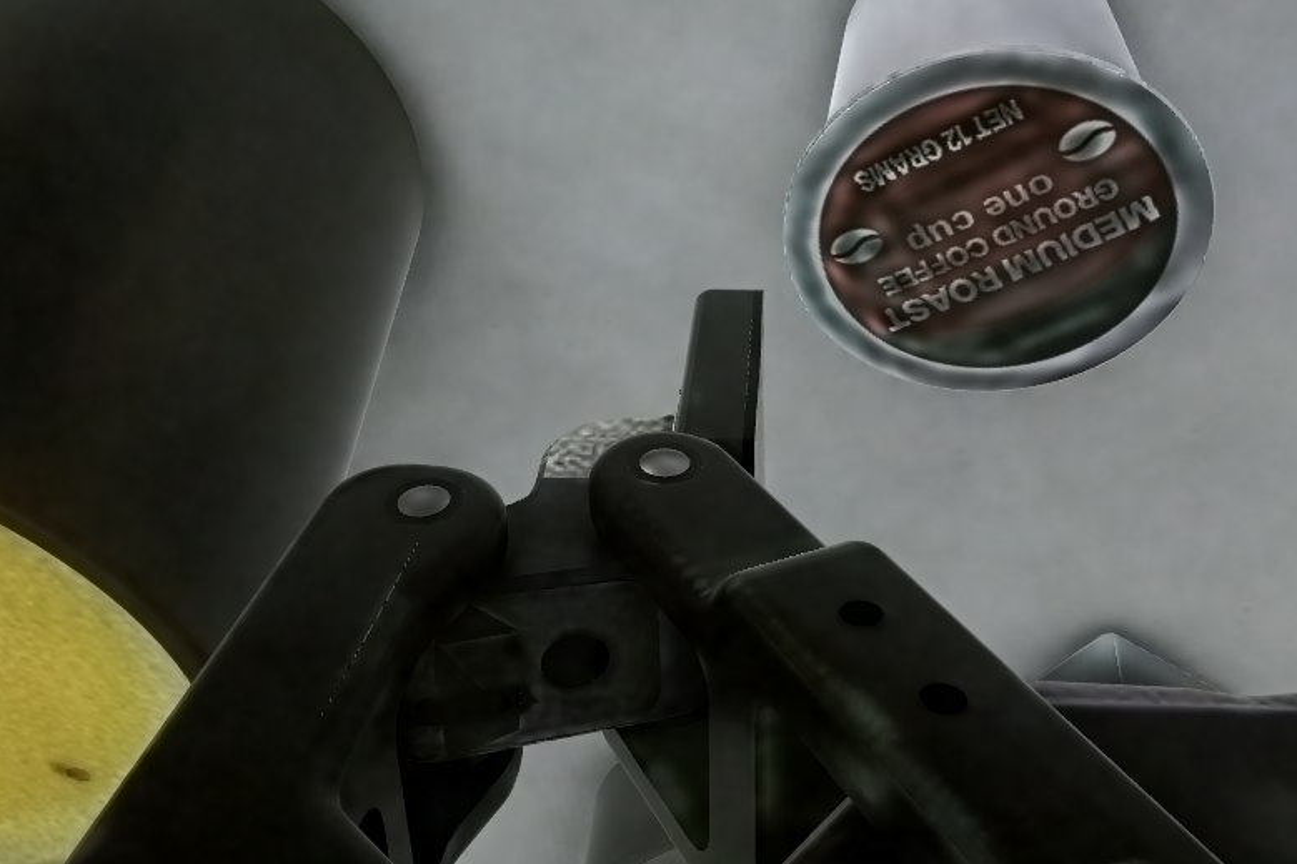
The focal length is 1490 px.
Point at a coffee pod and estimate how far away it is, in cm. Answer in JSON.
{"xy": [948, 134], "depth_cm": 16.6}
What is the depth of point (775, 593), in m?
0.095
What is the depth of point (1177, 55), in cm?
20.9
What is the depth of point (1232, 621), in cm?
28.7
